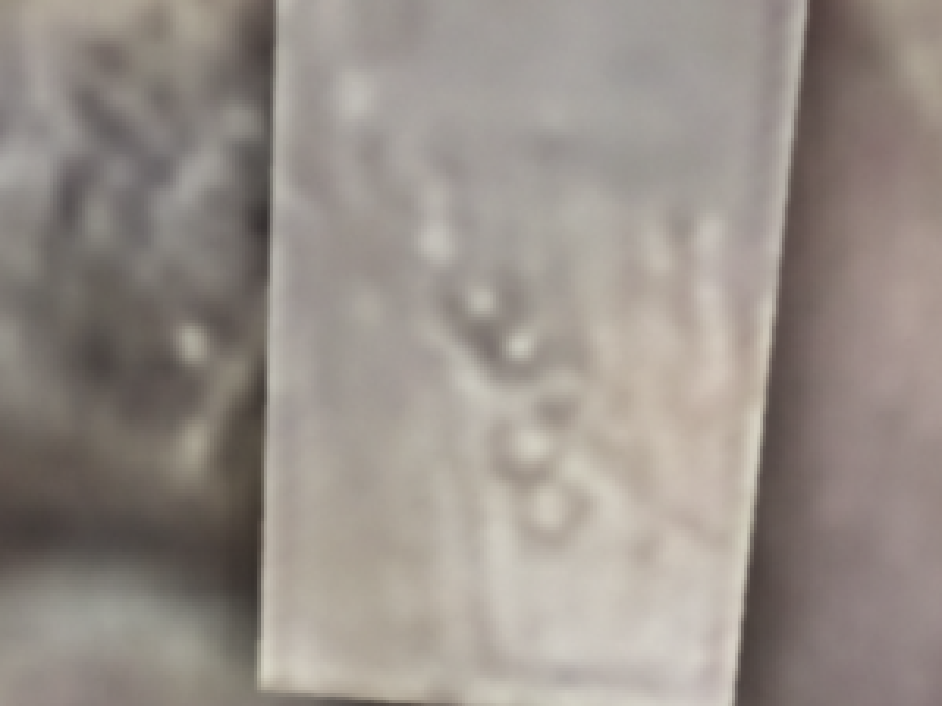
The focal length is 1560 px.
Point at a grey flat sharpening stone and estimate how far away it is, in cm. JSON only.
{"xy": [601, 51], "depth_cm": 14.1}
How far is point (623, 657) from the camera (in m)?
0.152
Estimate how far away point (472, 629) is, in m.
0.151
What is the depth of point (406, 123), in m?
0.142
